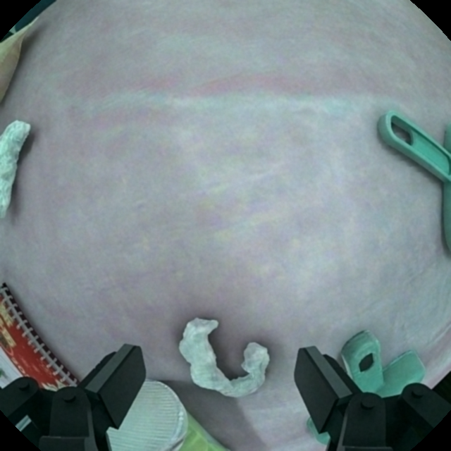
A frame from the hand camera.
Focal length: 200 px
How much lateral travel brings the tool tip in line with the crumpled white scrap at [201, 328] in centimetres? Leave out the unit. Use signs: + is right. -0.9
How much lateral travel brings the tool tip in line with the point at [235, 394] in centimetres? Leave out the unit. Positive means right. 0.9
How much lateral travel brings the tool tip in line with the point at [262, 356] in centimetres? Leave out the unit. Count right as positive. 2.4
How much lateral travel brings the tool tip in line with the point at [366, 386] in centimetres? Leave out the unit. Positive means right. 11.8
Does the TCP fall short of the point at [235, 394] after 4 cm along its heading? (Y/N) N
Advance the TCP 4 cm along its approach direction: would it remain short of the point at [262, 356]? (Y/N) N
